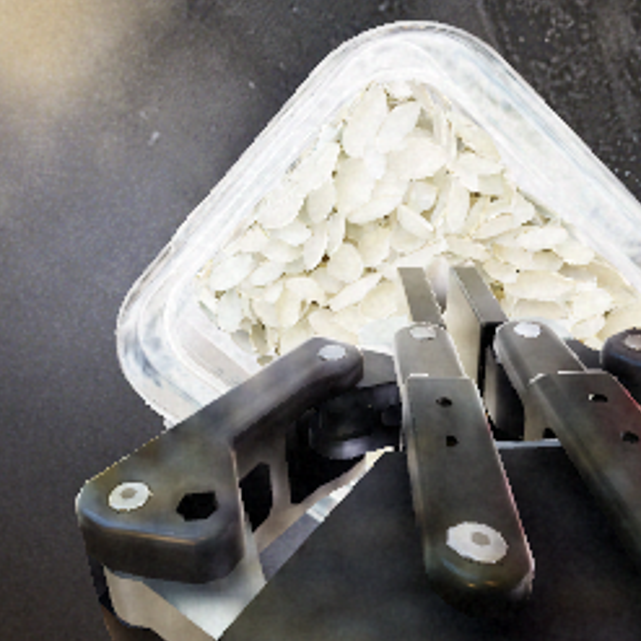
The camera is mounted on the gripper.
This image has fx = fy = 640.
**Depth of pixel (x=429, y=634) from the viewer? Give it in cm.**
7 cm

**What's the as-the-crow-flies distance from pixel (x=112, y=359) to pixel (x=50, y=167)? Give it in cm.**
8 cm

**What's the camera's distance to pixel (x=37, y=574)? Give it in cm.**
33 cm

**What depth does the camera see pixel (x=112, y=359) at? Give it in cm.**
27 cm

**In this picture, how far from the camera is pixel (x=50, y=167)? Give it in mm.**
235 mm

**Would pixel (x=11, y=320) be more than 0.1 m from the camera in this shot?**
yes

